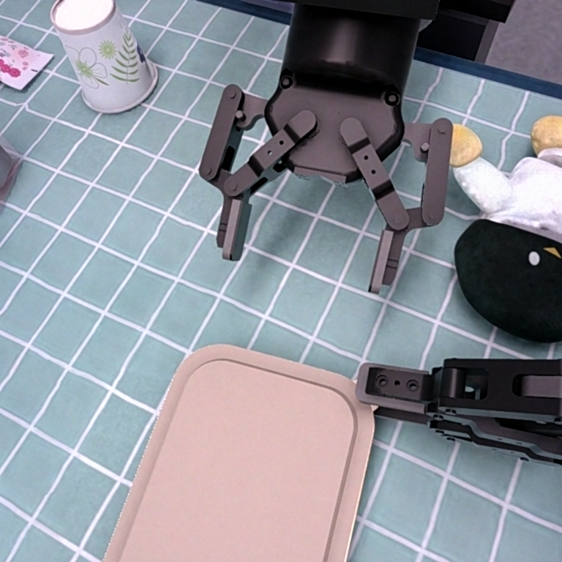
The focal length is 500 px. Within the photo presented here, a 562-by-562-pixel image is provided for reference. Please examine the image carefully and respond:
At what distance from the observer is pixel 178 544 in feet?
0.872

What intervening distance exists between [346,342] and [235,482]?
0.434ft

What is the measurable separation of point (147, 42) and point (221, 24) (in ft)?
0.254

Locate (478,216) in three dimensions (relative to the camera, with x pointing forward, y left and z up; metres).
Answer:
(0.397, -0.157, 0.051)

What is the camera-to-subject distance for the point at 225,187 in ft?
0.998

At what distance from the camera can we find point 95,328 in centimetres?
38.4

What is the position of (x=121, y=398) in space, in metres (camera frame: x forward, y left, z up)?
(0.360, 0.115, -0.085)

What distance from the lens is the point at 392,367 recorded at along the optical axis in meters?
0.275

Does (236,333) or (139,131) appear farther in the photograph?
(139,131)

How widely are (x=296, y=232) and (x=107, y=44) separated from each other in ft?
0.735

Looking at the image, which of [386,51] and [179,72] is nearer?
[386,51]

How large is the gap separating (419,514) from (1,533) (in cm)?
27.3

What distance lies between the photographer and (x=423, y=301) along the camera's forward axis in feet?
1.219

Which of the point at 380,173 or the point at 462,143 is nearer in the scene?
the point at 380,173

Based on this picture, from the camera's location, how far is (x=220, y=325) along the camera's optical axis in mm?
376

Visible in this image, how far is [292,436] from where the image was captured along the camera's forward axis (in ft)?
0.931

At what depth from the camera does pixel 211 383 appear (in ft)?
0.987
